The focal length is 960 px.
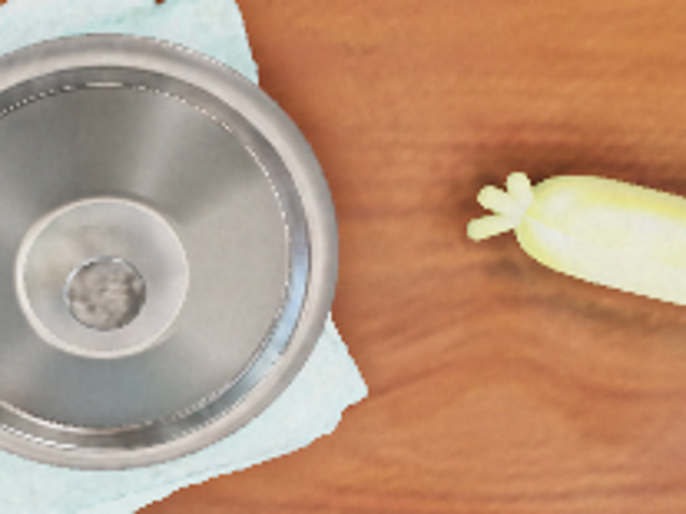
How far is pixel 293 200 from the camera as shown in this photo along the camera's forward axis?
20.7 centimetres

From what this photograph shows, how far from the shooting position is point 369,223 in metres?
0.22

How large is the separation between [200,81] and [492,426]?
11.5cm

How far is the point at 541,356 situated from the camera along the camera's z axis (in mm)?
245

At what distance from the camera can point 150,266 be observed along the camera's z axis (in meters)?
0.20

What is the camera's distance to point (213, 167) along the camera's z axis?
0.20 metres

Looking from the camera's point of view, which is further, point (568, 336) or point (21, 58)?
point (568, 336)

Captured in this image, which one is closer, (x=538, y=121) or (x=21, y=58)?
(x=21, y=58)

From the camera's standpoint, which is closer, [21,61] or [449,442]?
[21,61]

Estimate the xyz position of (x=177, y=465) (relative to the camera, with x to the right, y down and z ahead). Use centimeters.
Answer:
(-4.0, 5.0, 22.8)

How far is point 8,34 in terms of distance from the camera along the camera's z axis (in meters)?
0.18

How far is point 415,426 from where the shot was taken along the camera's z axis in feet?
0.80

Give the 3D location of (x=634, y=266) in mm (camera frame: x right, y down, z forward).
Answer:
(56, 3, 215)

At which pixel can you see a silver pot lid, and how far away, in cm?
(200, 253), 20.4 cm

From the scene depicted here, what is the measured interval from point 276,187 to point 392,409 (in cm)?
6.8

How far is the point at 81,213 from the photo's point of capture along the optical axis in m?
0.19

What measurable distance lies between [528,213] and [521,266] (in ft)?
0.07
